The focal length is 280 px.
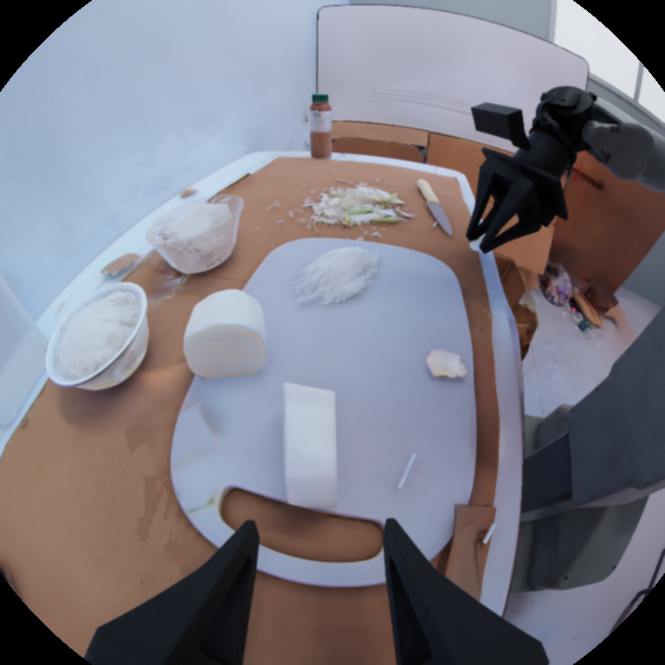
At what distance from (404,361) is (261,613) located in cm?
19.8

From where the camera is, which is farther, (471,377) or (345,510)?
(471,377)

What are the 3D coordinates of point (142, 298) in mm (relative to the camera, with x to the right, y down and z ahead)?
(-160, -29, 200)

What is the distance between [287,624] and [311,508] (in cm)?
7.7

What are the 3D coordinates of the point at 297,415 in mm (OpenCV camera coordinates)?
(-16, 37, 122)

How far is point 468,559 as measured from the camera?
0.111 m

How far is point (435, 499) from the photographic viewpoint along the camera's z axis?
0.141 metres

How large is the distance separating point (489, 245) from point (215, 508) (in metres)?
0.323

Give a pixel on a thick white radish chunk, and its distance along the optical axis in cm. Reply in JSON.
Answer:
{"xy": [317, 404], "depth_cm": 13.0}

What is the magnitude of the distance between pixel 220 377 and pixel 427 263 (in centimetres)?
23.5

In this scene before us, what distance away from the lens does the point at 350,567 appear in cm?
11.7

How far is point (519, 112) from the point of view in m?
0.145

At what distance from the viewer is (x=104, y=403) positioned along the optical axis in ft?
0.599

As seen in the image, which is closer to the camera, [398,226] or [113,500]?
[113,500]

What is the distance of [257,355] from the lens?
0.187 m

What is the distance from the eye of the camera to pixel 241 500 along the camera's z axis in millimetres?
146

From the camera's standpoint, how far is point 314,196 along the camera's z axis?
42.3 cm

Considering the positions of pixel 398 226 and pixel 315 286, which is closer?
pixel 315 286
